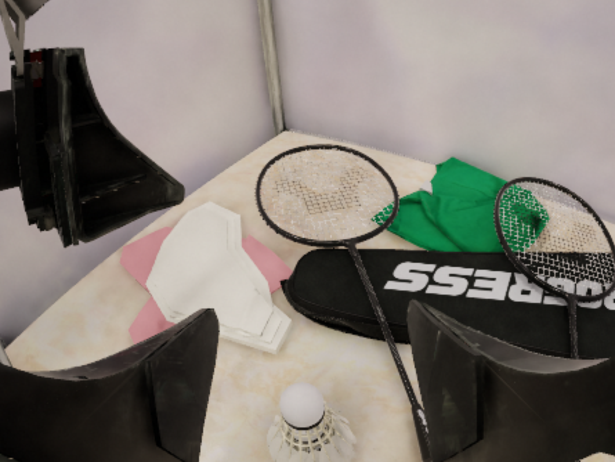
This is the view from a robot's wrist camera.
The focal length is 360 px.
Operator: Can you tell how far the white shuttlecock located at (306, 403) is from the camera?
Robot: Approximately 18.8 cm.
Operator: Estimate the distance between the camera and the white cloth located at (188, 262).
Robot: Approximately 46.0 cm.
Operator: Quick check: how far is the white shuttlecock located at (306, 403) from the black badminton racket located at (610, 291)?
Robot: Approximately 39.8 cm.
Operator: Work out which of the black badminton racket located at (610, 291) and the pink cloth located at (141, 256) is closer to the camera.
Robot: The black badminton racket.
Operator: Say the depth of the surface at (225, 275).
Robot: Approximately 43.8 cm.
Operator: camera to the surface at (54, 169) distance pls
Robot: Approximately 14.2 cm.
